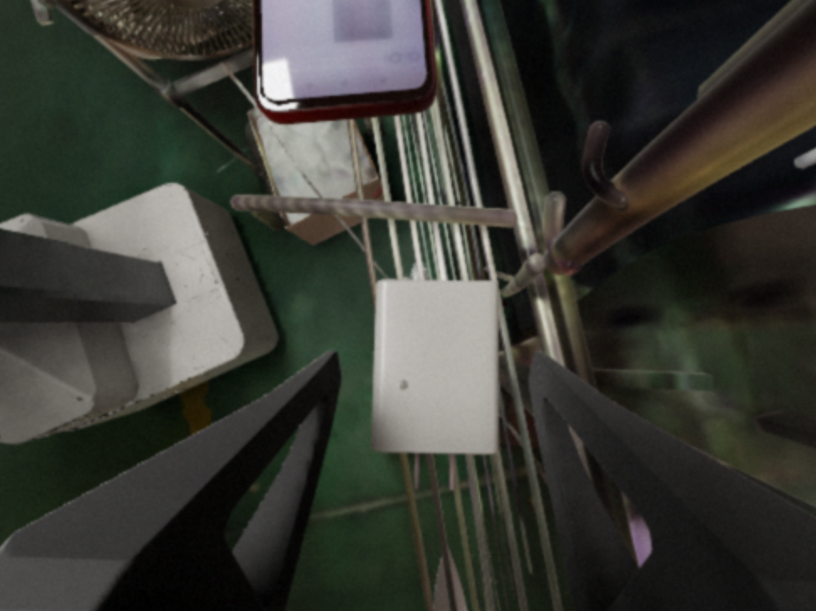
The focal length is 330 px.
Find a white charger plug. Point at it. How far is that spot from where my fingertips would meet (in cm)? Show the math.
Where the fingertips would meet: pixel (434, 368), depth ≈ 11.6 cm
White charger plug: pixel (450, 391), depth ≈ 11.2 cm
Ahead = object depth - fingertip depth = 11.2 - 11.6 = -0.4 cm
Right of the fingertips ≈ 0.6 cm
Down from the fingertips ≈ 0.8 cm
Distance = √(ahead² + right² + down²) = √((-0.4)² + 0.6² + 0.8²) = 1.1 cm
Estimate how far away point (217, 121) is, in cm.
114.7
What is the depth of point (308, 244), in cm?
109.7
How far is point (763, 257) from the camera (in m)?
1.087
